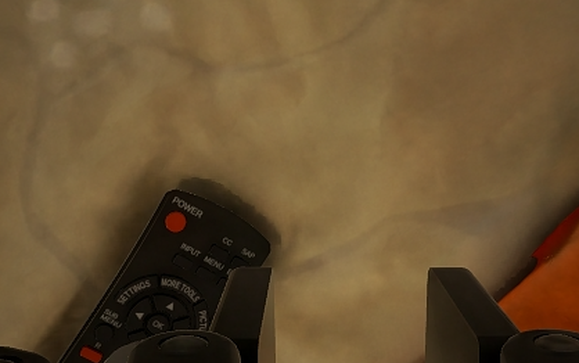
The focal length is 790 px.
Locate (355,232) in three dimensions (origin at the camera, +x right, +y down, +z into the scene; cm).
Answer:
(2.7, 2.1, 33.0)

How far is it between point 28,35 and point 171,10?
0.203ft

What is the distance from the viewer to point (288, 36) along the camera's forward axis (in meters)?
0.34

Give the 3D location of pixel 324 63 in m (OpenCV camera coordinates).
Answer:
(0.015, -0.049, 0.330)

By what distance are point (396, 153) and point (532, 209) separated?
2.62 inches

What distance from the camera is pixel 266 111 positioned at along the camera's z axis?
33.4 cm

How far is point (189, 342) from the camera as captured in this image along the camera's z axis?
0.08 metres

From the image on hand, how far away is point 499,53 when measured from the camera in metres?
0.34

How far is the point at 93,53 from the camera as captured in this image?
32.6 cm

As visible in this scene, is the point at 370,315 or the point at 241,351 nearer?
the point at 241,351

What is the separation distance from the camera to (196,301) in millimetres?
319

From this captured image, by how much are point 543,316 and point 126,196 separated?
17.5 centimetres

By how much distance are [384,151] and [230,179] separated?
2.56 inches

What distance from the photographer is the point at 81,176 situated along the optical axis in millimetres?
322

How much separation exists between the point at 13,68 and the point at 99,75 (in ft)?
0.12

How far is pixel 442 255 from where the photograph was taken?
333 millimetres

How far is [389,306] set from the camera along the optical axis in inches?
13.25

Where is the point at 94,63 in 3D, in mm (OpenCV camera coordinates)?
(-79, -48, 326)

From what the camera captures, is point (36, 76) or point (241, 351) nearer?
point (241, 351)

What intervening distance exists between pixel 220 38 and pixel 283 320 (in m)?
0.12
